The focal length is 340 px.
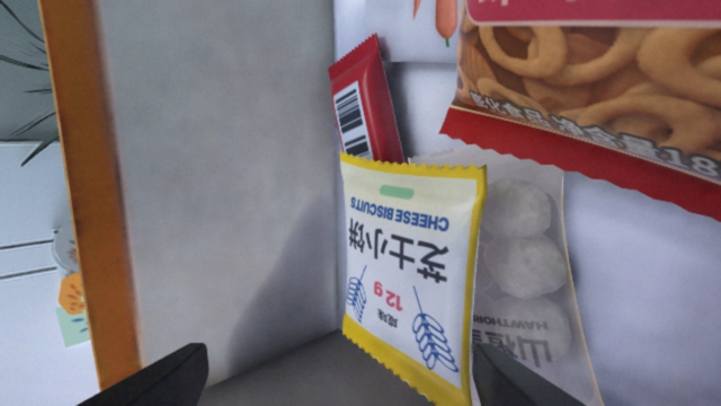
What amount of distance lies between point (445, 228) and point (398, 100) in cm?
6.8

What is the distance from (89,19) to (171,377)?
0.365ft

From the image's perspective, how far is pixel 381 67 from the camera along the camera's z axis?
131mm

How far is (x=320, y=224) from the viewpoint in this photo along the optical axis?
0.179 m

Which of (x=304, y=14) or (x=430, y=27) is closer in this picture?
(x=430, y=27)

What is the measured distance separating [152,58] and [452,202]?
0.114m

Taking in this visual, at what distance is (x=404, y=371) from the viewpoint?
4.85 inches

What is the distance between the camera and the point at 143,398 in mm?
69

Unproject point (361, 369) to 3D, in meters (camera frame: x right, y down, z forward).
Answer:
(0.000, 0.079, 0.164)

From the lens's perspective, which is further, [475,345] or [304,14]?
[304,14]

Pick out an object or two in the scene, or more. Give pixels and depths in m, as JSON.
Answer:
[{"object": "red snack packet", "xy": [377, 137], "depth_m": 0.129}]

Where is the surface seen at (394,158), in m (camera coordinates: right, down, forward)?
(0.013, -0.017, 0.131)

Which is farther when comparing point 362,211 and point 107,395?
point 362,211

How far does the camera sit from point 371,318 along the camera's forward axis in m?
0.127

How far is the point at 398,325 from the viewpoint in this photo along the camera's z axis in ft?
0.377

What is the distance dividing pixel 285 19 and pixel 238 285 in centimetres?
12.0

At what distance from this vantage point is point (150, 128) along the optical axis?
0.407 ft

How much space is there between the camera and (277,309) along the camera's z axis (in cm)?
17.0
